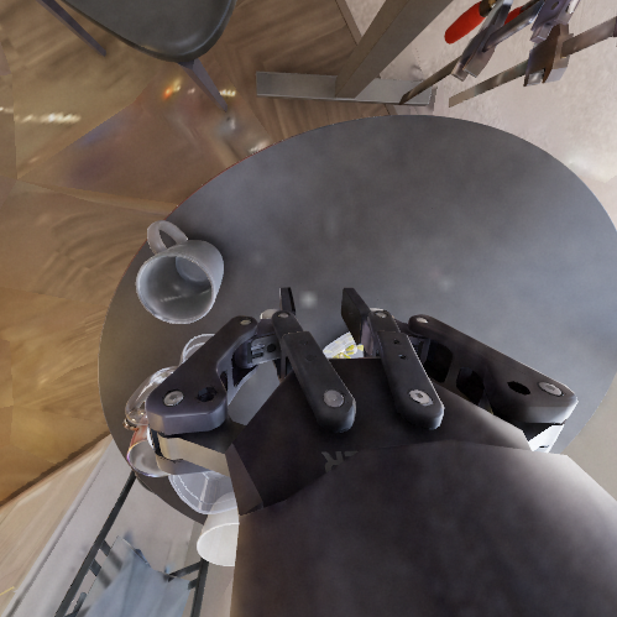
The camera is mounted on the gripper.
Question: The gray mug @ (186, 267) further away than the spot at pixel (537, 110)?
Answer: No

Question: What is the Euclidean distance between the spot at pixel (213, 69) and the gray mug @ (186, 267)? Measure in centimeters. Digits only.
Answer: 91.4

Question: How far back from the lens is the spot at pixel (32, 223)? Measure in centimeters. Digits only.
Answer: 89.5

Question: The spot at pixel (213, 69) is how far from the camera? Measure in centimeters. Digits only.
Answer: 74.9

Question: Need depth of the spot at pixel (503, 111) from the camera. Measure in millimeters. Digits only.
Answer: 975

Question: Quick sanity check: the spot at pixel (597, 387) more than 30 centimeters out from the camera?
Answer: Yes

